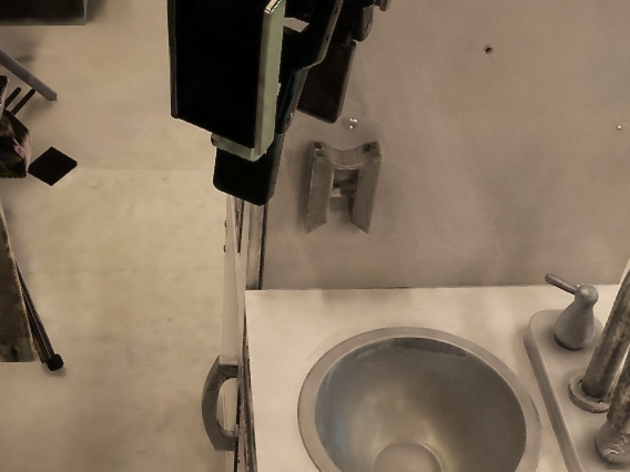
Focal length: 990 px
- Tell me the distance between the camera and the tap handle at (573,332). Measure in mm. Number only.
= 681
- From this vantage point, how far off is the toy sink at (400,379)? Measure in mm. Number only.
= 728
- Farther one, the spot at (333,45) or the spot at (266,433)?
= spot at (266,433)
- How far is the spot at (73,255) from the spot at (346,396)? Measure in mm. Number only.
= 740
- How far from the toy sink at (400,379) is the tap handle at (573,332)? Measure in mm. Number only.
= 133
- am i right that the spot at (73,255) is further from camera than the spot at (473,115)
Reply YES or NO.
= YES
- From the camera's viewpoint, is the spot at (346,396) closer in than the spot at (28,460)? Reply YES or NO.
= YES
